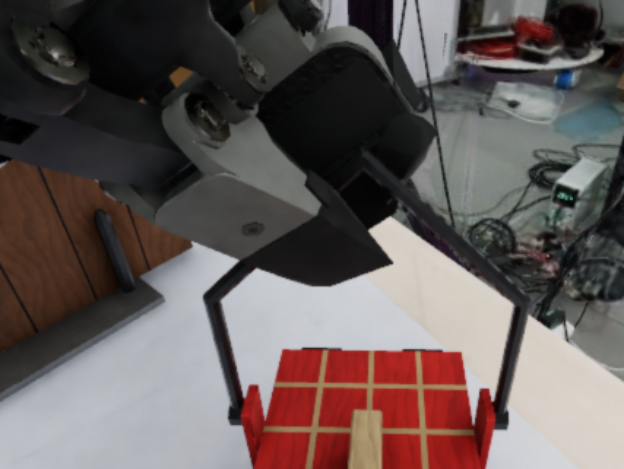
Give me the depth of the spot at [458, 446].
Around 15.6 centimetres
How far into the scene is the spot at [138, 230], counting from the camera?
Around 32.6 centimetres
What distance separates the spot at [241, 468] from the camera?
Around 23.0 centimetres
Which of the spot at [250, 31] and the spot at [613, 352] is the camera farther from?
The spot at [613, 352]
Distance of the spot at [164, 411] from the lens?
Around 26.0 centimetres
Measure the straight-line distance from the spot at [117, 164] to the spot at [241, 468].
Around 19.1 centimetres
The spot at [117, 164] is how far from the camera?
Around 7.7 centimetres
